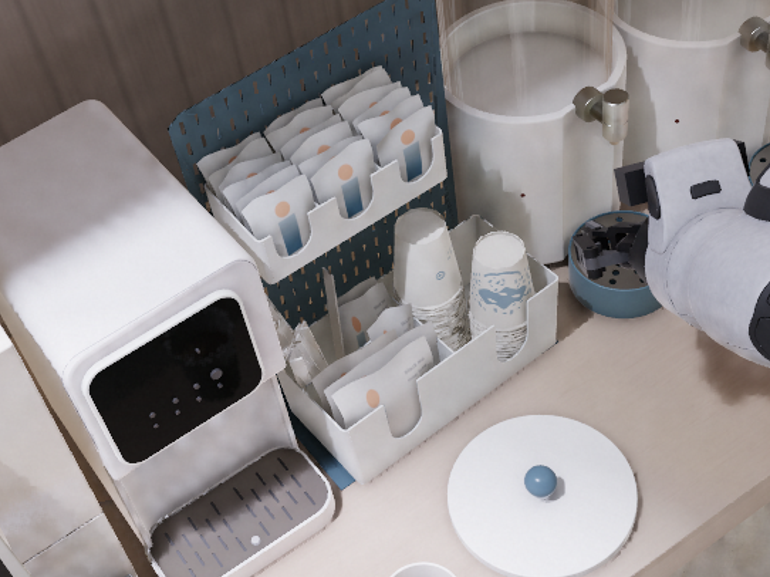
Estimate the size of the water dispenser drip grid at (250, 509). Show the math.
Actual size ≈ 17.9 cm
Edges: (161, 569), (312, 469)
Apparent size = √((312 − 161)² + (569 − 469)²) = 181 px
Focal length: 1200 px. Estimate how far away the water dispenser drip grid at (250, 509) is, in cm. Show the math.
Depth = focal length × actual size ÷ apparent size = 1200 × 17.9 ÷ 181 = 118.7 cm
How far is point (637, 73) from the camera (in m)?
1.301
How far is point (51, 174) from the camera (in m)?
1.089
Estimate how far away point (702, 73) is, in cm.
126.6
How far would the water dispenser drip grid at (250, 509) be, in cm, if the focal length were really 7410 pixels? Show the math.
Depth = focal length × actual size ÷ apparent size = 7410 × 17.9 ÷ 181 = 732.8 cm
